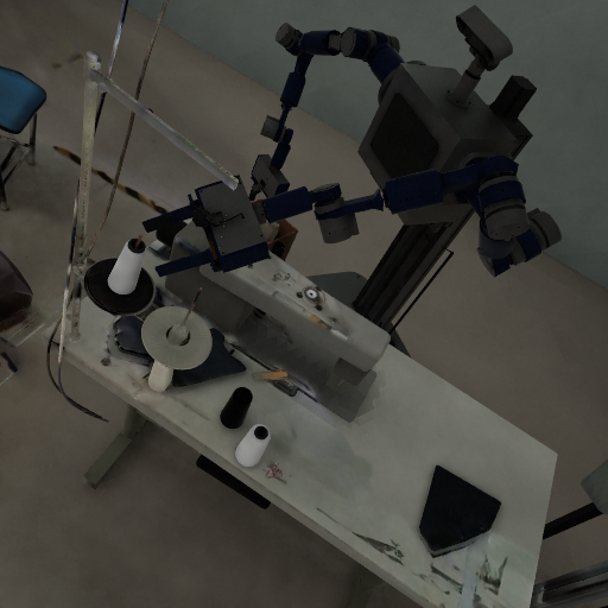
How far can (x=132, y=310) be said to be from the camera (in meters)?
0.954

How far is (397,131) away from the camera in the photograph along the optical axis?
134.0 cm

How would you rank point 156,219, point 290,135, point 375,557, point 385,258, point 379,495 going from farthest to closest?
point 385,258 > point 290,135 > point 379,495 > point 375,557 > point 156,219

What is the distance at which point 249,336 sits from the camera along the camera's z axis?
1359 millimetres

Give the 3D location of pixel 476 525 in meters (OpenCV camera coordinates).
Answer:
(0.391, 0.501, 1.236)

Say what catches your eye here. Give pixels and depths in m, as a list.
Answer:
- thread stand [191, 342]: 0.970 m
- blue bench [12, 95]: 2.115 m
- black thread cone [239, 410]: 1.137 m
- white thread cone [130, 266]: 0.906 m

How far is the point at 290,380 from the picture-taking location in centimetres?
131.9

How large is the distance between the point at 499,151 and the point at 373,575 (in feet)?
4.317

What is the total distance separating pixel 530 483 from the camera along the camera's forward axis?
4.481ft

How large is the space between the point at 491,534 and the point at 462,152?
34.12 inches

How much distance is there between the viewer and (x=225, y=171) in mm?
663

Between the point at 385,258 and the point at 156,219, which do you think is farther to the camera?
the point at 385,258

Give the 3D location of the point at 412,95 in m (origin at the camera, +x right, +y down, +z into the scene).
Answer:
(0.255, -0.490, 1.283)

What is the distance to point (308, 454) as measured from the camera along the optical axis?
1.219 metres

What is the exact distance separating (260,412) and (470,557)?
1.833 feet

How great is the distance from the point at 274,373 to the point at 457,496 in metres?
0.512

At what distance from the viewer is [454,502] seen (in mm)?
1251

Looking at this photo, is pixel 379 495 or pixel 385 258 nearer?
pixel 379 495
